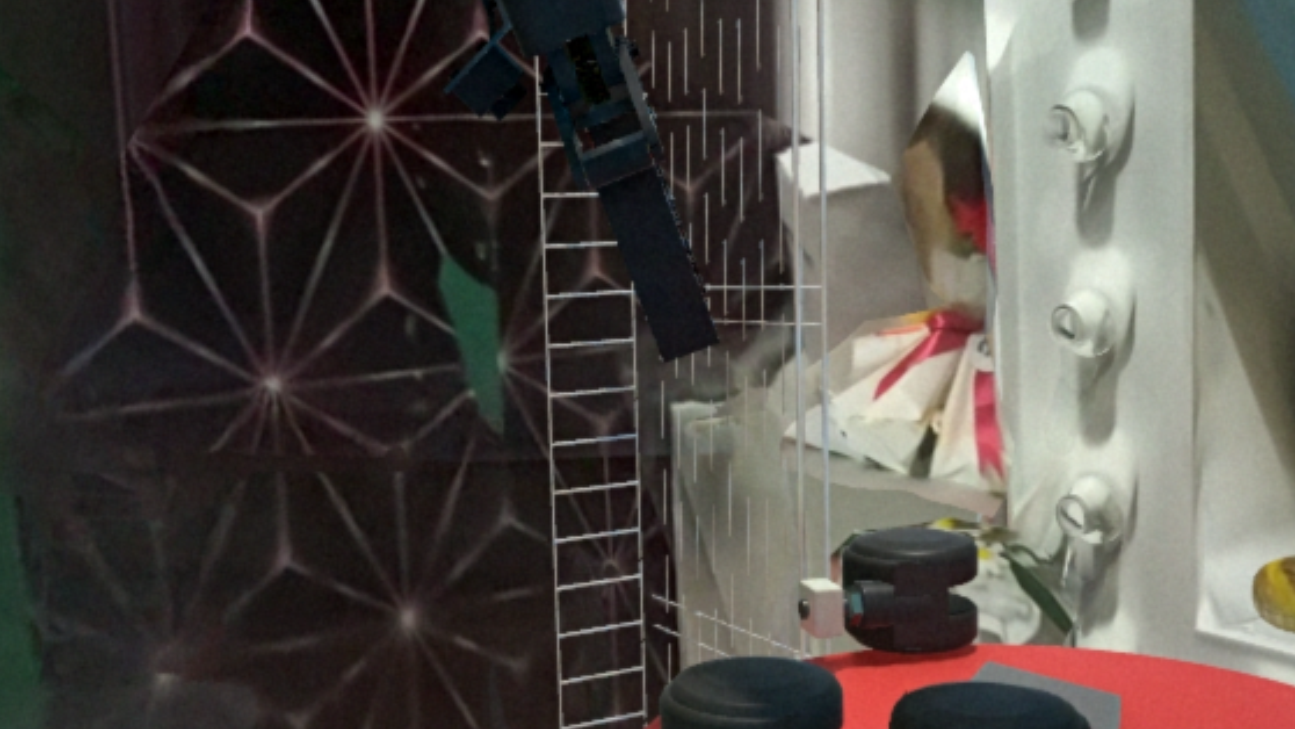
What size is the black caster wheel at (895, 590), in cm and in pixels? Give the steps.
Actual size ≈ 5.7 cm
Edges: (798, 590), (949, 590)
Size in pixels = 949 − 798 = 151 px
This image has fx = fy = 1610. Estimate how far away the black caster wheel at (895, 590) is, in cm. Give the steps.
Distance = focal length × actual size / size in pixels = 1610 × 5.7 / 151 = 60.8 cm
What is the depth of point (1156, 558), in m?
1.50
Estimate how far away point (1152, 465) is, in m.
1.49
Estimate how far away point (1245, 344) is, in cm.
145.0
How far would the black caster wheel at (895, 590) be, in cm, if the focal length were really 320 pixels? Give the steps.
Distance = focal length × actual size / size in pixels = 320 × 5.7 / 151 = 12.1 cm
